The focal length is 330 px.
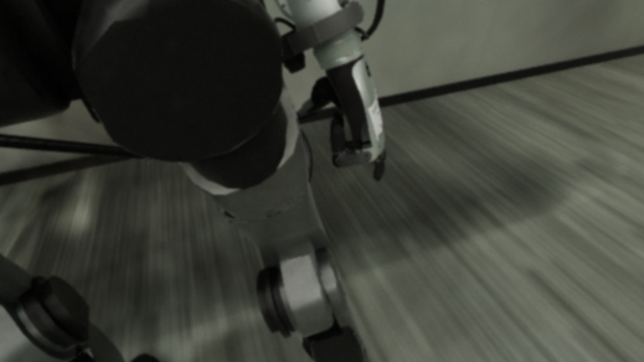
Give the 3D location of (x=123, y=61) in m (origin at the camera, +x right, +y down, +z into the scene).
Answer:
(-0.068, -0.041, 0.107)

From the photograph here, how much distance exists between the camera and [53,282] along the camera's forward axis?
0.337 m

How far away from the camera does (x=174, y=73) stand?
120mm

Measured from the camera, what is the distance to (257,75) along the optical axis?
13.9 centimetres

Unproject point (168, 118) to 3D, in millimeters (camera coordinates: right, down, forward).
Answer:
(-66, -27, 133)

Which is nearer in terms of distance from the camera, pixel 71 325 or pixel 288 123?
pixel 288 123

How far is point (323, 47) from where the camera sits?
271mm

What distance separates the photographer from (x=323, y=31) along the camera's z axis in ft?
0.820

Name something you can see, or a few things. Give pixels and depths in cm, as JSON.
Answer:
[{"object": "black clothes rack", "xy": [40, 145], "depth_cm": 51.0}]

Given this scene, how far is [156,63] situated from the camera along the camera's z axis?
4.46 inches

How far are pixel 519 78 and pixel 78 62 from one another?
6.428 ft

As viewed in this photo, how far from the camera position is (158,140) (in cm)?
13.9

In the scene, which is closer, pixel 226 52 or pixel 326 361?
pixel 226 52

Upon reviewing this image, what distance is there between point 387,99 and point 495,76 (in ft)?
1.886

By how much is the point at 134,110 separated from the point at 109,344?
0.456 m

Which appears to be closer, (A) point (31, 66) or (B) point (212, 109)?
(A) point (31, 66)

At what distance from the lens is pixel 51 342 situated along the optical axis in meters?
0.308
